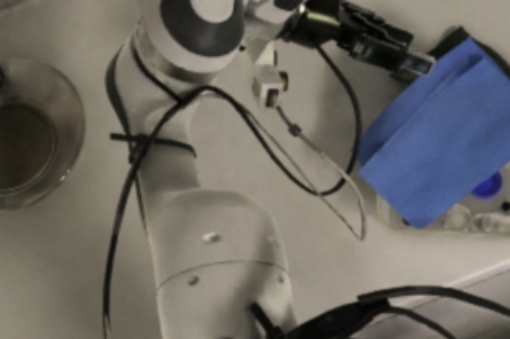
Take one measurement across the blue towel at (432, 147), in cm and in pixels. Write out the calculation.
Real size ≈ 19.6 cm
Endpoints: (381, 196), (508, 77)
Size in the image = √((508 − 381)² + (196 − 77)²) = 174 px
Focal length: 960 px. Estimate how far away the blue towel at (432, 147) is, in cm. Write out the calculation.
Distance = focal length × real size ÷ size in the image = 960 × 19.6 ÷ 174 = 108.1 cm
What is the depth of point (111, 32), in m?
1.315
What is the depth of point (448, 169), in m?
1.088
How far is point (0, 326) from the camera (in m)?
1.157
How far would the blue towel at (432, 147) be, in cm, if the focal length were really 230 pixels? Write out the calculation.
Distance = focal length × real size ÷ size in the image = 230 × 19.6 ÷ 174 = 25.9 cm
